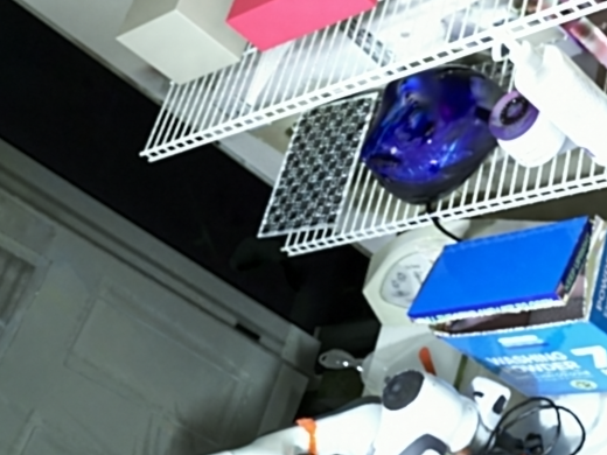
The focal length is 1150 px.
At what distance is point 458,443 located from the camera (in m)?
1.709

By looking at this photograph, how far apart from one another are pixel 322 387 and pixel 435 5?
6.330 feet

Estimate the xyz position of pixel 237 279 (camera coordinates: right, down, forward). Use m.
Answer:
(-0.201, 0.158, 3.630)

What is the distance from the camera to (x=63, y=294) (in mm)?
3164

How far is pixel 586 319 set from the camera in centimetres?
165.2

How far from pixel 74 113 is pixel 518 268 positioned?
6.270 feet

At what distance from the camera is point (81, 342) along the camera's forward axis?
3194 millimetres

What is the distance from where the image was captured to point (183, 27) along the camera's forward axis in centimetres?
187.6

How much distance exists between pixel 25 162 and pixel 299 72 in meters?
1.145

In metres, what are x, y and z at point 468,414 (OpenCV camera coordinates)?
(0.244, 0.274, 1.710)

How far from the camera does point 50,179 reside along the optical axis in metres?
3.164

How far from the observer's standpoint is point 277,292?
3734 millimetres

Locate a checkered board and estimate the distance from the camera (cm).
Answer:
[302,175], 217.0 cm

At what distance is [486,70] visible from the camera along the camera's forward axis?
6.768 feet

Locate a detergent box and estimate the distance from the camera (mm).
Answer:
(571, 303), 1958 mm
